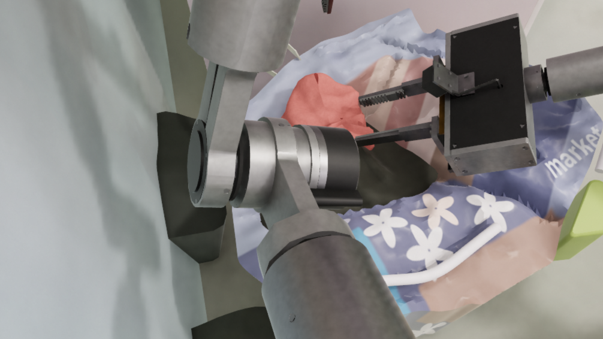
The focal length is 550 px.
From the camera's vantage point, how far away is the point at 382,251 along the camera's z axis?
54.7 cm

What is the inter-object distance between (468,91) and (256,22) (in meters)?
0.307

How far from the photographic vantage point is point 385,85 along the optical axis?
708mm

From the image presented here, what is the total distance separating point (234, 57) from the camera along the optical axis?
0.303 m

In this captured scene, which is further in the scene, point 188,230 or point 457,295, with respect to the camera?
point 188,230

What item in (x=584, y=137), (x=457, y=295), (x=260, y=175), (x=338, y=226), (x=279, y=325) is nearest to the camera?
(x=279, y=325)

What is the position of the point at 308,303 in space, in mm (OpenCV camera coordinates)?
(4, 65, 264)

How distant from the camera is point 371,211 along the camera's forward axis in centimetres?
58.2

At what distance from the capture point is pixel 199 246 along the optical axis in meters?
0.802

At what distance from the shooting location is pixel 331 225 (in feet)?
1.009

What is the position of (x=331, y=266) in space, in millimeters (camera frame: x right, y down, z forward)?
(15, 49, 276)

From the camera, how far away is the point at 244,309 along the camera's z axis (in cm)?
71.9

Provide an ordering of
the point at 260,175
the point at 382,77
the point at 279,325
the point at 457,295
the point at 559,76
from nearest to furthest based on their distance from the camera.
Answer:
the point at 279,325 → the point at 260,175 → the point at 559,76 → the point at 457,295 → the point at 382,77

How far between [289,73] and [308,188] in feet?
1.355

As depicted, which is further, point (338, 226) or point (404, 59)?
point (404, 59)

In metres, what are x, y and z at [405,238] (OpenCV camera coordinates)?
(0.106, 0.071, 0.553)

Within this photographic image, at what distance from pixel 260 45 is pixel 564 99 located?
1.138 feet

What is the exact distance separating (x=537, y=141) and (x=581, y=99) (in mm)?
72

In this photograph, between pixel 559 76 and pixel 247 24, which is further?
pixel 559 76

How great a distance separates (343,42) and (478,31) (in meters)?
0.213

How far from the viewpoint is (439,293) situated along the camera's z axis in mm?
567

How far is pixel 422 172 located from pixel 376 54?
0.610 feet

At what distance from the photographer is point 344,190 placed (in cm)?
38.7
